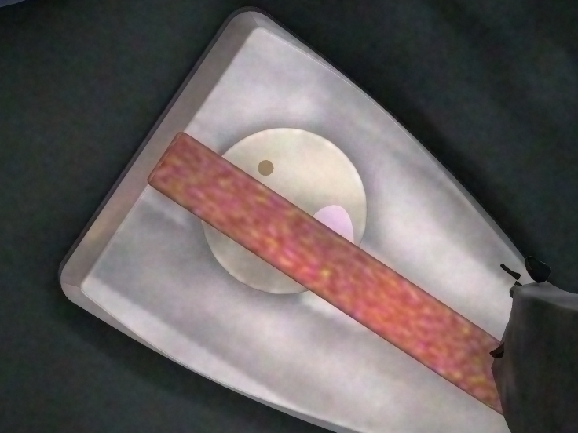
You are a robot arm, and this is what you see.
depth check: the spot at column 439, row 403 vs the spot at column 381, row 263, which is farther Farther: the spot at column 439, row 403
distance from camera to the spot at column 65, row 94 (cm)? Somewhere near 21.2cm.
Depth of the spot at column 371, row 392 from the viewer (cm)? Roughly 19.6cm from the viewpoint.
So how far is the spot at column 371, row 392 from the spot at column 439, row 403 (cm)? Best guess: 1.5cm.
